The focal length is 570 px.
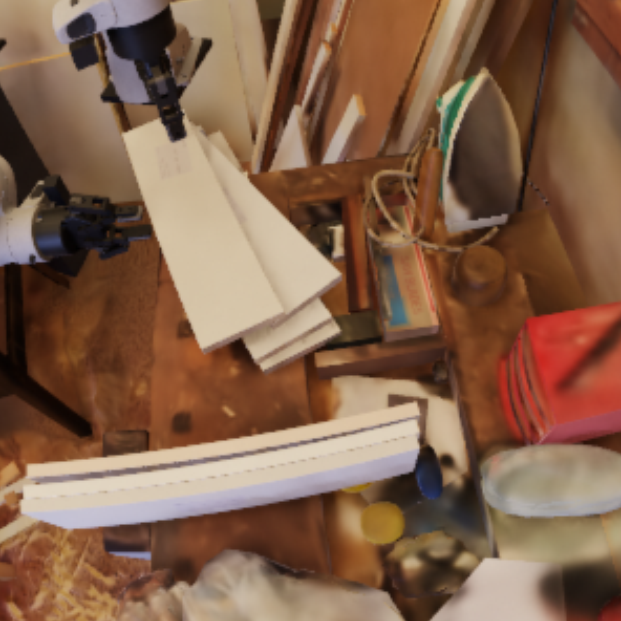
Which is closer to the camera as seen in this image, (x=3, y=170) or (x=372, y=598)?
(x=372, y=598)

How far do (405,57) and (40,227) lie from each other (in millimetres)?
668

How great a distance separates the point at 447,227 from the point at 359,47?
0.614 meters

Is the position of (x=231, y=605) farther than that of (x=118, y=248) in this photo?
No

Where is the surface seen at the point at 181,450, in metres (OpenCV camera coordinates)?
(-0.135, 0.148, 0.581)

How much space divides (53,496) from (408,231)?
58.7 centimetres

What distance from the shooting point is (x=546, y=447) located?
60.7cm

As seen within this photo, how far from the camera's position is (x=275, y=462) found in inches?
22.31

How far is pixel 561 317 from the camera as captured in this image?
0.600 m

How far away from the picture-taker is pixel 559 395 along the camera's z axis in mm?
559

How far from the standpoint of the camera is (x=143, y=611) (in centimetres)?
55.5

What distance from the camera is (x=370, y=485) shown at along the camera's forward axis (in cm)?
68.8

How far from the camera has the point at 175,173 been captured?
840 millimetres

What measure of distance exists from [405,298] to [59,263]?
138.9cm

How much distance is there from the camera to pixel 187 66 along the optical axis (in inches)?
40.94

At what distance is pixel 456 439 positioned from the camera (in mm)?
714

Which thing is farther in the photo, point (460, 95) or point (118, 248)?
point (118, 248)

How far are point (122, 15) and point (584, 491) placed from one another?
0.697 metres

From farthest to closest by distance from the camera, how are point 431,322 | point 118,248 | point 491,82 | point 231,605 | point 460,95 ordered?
point 118,248 > point 431,322 > point 460,95 > point 491,82 > point 231,605

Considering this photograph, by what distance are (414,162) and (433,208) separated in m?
0.126

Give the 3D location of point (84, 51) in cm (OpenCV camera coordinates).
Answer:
(-23.1, -24.7, 49.6)

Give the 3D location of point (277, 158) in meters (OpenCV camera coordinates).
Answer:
(-0.101, -0.453, 1.666)

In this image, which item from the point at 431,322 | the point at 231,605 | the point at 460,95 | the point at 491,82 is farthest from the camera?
the point at 431,322
